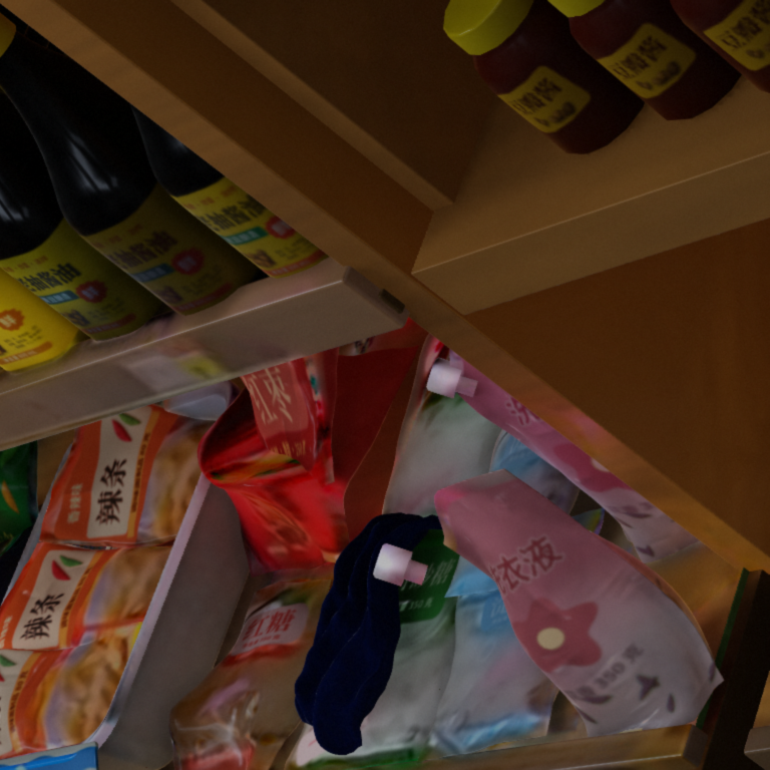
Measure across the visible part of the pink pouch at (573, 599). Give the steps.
Physical size ≈ 8.7 cm
Opposite edges: (518, 641), (633, 555)
Apparent size = √((633 - 518)² + (641 - 555)²) = 144 px
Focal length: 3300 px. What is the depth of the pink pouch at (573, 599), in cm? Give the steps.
Distance from the camera = focal length × physical size / apparent size = 3300 × 8.7 / 144 = 199.4 cm
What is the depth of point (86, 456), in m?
2.496
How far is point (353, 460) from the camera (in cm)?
229.9
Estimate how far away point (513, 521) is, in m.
1.867
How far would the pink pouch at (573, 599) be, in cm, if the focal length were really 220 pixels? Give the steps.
Distance from the camera = focal length × physical size / apparent size = 220 × 8.7 / 144 = 13.3 cm
